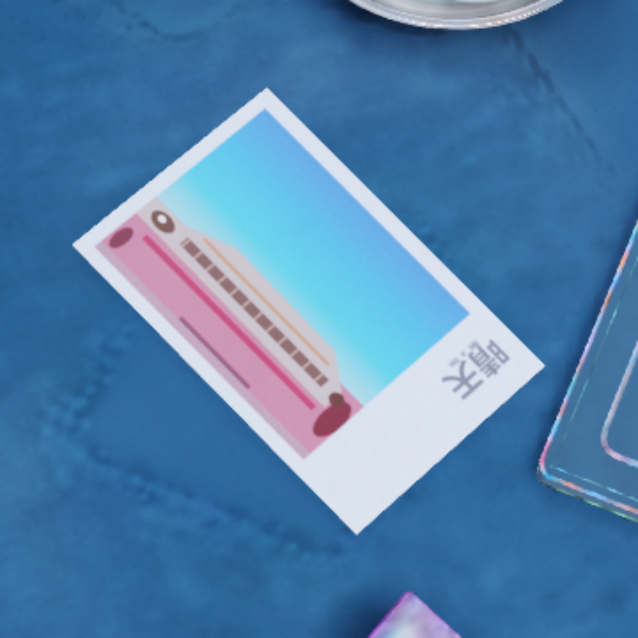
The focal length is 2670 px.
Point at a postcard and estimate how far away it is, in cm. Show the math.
Location: (298, 273)
Endpoints: (170, 165), (450, 450)
Apparent size = √((450 − 170)² + (450 − 165)²) = 400 px
Physical size ≈ 13.7 cm
Distance from the camera = focal length × physical size ÷ apparent size = 2670 × 13.7 ÷ 400 = 91.4 cm
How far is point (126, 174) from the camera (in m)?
0.91
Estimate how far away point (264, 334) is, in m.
0.89
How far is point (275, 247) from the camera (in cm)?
90.4
